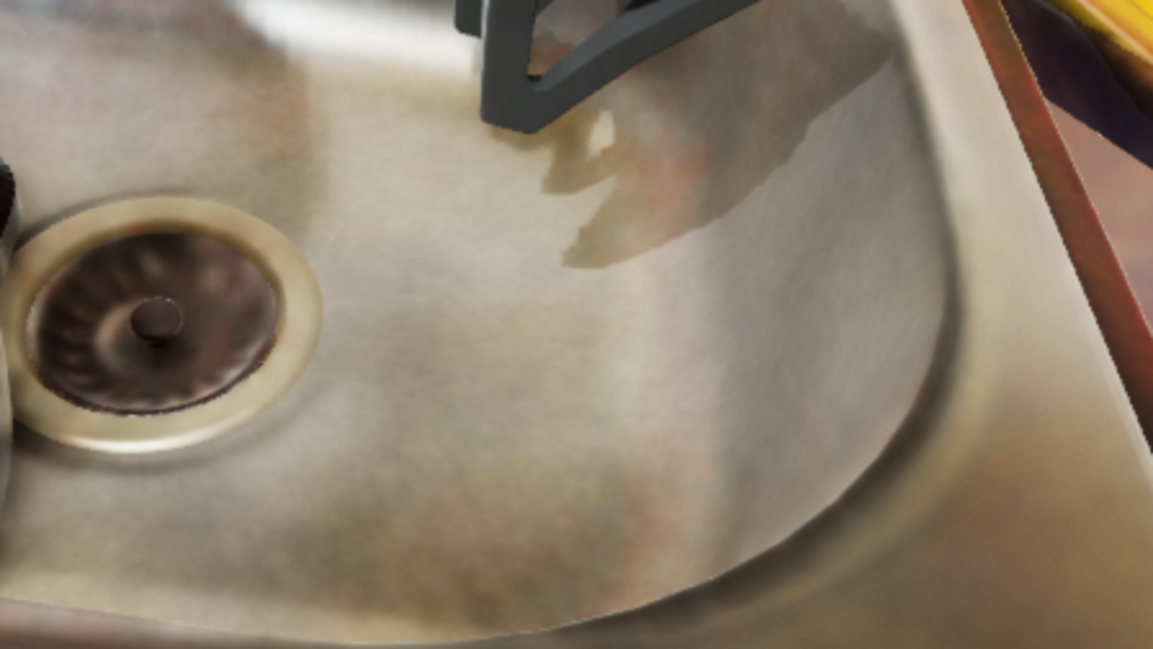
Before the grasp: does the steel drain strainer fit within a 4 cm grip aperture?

No

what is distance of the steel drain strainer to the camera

33.9 cm

